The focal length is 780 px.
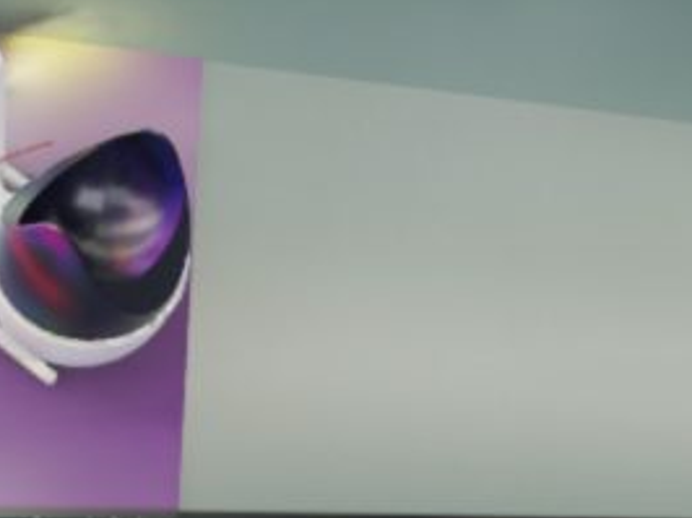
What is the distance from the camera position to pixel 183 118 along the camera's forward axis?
628 millimetres

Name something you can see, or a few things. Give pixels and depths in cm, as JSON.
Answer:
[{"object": "housing", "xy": [79, 269], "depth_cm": 37.8}]

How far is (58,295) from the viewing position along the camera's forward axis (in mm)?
395

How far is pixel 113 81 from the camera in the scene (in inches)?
24.82

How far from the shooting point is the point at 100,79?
2.061 ft

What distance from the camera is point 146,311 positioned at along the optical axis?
43.2cm

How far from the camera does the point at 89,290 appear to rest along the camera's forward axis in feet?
1.279
